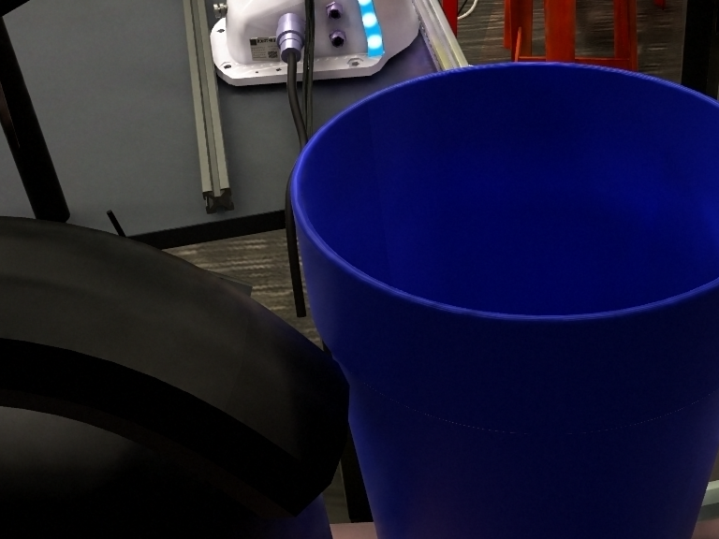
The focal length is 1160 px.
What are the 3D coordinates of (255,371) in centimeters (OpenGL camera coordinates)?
(-1.7, -1.7, -19.0)

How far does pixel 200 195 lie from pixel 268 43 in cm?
20.6

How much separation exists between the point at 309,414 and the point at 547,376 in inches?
1.59

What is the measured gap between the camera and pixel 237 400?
0.186m

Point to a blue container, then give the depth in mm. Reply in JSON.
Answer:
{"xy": [554, 369], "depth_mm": 183}

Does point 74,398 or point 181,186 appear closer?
point 74,398

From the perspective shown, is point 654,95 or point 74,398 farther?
point 654,95

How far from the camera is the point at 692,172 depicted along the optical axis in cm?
23.3

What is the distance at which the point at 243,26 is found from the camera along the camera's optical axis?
1164 millimetres

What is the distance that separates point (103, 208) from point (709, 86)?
1637mm

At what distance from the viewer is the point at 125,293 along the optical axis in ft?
0.605

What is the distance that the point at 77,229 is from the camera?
0.195m

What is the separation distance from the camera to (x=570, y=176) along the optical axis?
25.2 centimetres

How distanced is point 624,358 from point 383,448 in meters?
0.059

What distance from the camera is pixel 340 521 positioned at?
5.701 ft

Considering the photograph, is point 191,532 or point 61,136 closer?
point 191,532

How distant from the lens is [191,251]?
226.2 cm

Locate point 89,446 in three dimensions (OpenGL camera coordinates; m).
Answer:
(-0.053, -0.035, -0.227)
